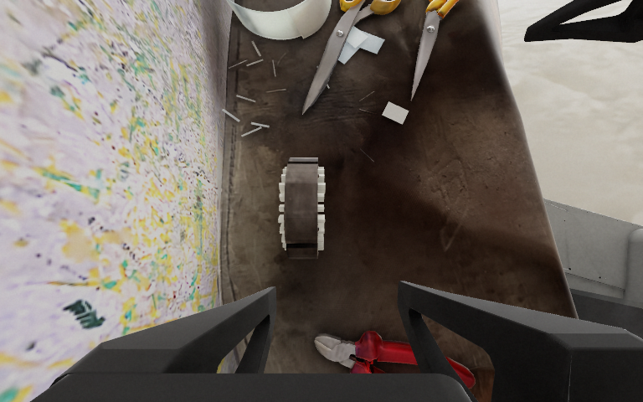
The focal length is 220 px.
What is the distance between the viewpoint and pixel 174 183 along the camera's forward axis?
0.196 meters

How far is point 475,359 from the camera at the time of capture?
24.9cm

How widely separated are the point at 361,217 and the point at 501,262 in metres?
0.177

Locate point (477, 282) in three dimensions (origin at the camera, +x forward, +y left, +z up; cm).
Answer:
(26.3, -18.5, -9.7)

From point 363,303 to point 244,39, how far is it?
38.9 centimetres

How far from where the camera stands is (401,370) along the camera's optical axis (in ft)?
0.808

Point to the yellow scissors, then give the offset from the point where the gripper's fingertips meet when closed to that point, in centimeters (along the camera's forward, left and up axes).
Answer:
(341, 33), offset (19.2, -1.9, 28.2)

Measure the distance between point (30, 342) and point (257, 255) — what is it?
18.0 cm

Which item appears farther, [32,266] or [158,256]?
[158,256]

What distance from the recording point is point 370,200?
278 mm

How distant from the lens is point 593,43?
871 mm

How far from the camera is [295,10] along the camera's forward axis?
0.290 meters

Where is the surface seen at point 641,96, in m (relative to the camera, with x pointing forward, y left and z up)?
(0.833, -1.206, 0.393)

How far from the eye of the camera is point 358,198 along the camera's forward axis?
0.915ft

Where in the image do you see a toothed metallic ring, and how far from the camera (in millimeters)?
(299, 239), 180 millimeters

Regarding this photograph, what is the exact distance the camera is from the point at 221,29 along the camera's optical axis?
0.360 m

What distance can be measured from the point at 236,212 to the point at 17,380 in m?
0.197

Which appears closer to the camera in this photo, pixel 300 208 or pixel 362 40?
pixel 300 208

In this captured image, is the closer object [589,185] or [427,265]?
[427,265]

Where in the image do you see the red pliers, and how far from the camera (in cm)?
(374, 345), 23.1 cm
